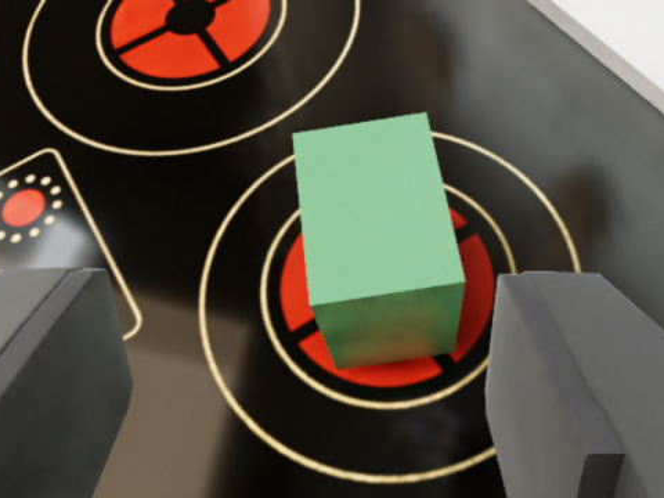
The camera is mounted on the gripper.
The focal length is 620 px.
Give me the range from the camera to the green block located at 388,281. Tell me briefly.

Maybe 10.5 cm.

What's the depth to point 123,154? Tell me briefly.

17.6 cm, roughly.

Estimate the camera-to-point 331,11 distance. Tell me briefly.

Maybe 19.2 cm.

